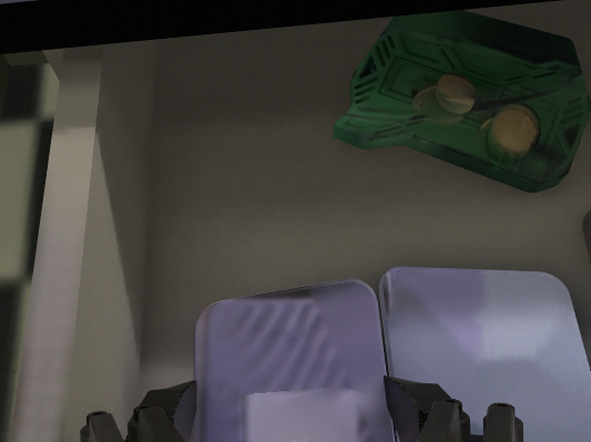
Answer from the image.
[request] need to line the fingers up with the green tray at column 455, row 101, which way, left or right?
[reply] right
[request] how much further forward from the fingertips to the green tray
(in inches)
[reply] about 2.7 inches
[request] Is the green tray higher or lower than the gripper's aim point in the wrist camera, and by what distance in inches?
[reply] up: 5.0 inches
